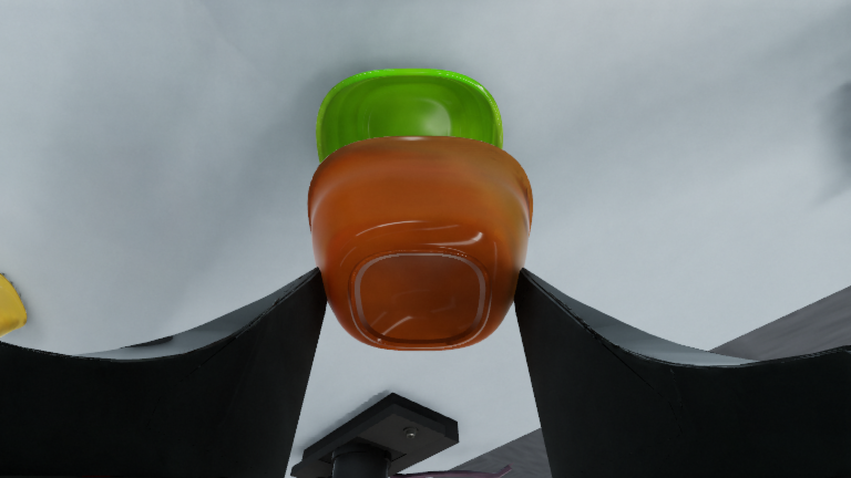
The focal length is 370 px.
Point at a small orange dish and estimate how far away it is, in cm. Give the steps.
Pixel: (420, 263)
Opposite edges: (311, 243), (528, 243)
Size in the image = 528 − 311 = 217 px
Actual size ≈ 7.9 cm
Depth = focal length × actual size ÷ size in the image = 370 × 7.9 ÷ 217 = 13.5 cm
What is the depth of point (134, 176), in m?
0.24
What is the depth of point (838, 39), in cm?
20.0
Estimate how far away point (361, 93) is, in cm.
20.3
